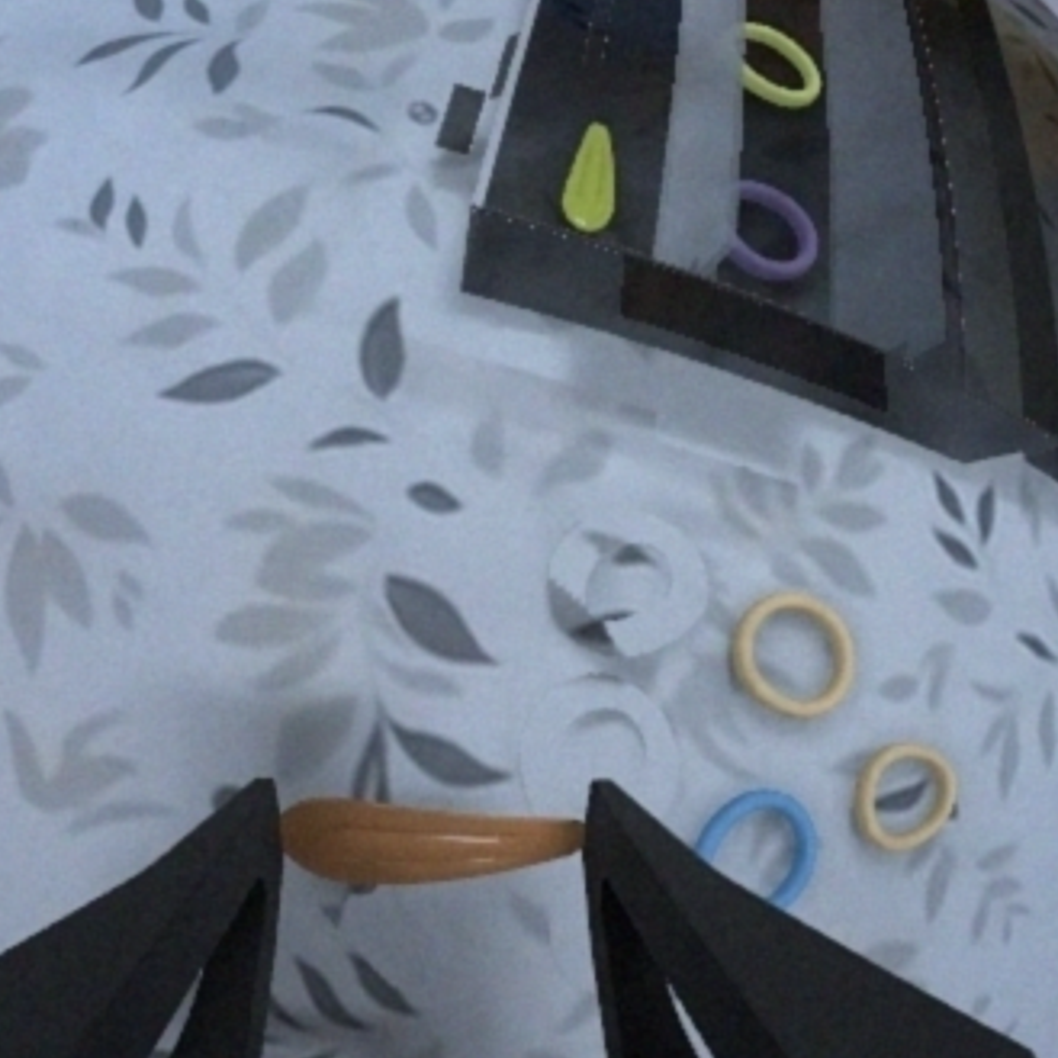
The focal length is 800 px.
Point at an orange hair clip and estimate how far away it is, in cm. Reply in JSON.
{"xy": [352, 844], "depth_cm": 11.1}
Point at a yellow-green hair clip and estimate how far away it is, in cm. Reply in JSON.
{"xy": [596, 188], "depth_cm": 22.2}
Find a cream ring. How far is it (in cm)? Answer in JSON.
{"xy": [943, 808], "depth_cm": 22.1}
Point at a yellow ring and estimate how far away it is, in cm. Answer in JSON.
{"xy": [770, 40], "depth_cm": 24.9}
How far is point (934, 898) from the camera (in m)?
0.224
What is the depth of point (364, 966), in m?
0.193
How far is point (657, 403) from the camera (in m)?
0.227
